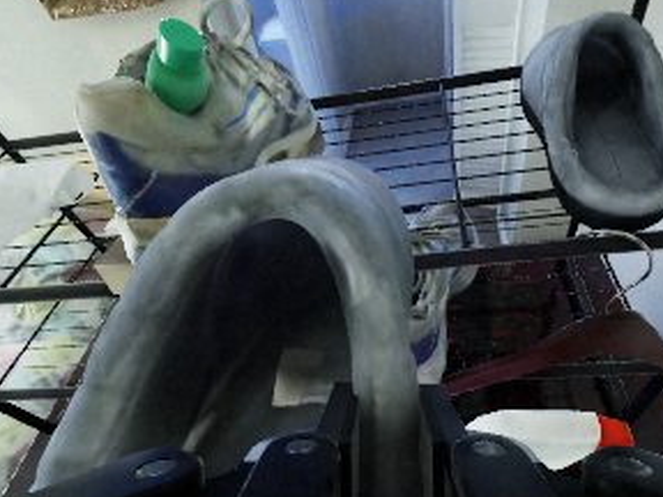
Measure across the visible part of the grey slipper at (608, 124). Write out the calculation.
Actual size ≈ 16.1 cm
Opposite edges: (568, 25), (650, 227)
Size in the image = √((650 − 568)² + (227 − 25)²) = 218 px
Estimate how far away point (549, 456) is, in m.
0.233
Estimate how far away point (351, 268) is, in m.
0.097
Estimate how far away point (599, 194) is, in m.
0.248
